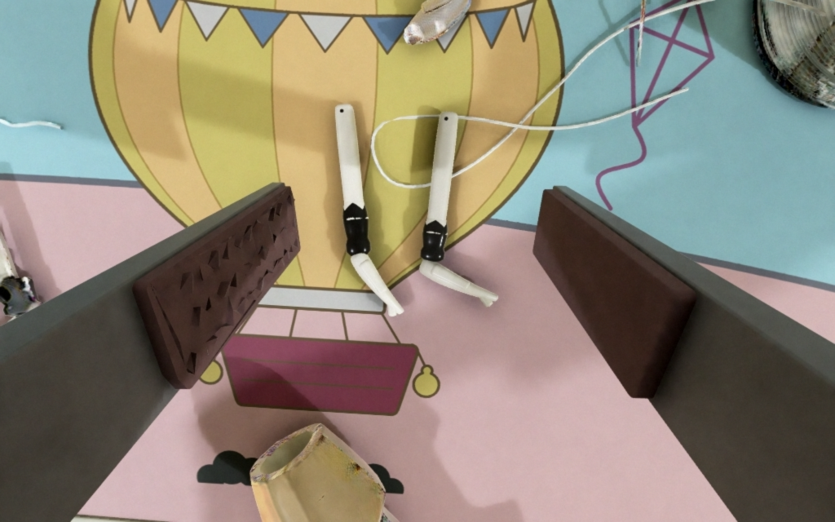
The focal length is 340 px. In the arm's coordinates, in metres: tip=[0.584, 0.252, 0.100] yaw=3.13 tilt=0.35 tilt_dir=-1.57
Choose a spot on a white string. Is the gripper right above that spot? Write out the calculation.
White string: at (590, 51)
Where the gripper would land: (419, 221)
Offset right in the image ≈ 0.070 m
Offset up in the image ≈ 0.072 m
Image right, in the arm's axes = (cos(yaw), sin(yaw)) = (cos(3.13), sin(3.13)) = (-1.000, 0.012)
Image up, in the arm's axes = (-sin(yaw), cos(yaw)) = (-0.012, -1.000)
Move = offset right · image right + offset up · image up = 0.070 · (-1.000, 0.012) + 0.072 · (-0.012, -1.000) = (-0.071, -0.071) m
Target = tip + move = (0.584, 0.252) + (-0.071, -0.071) = (0.513, 0.181) m
Length of the move = √((-0.071)² + (-0.071)²) = 0.100 m
Lined up (within 0.02 m)? 0.100 ≥ 0.02, so no
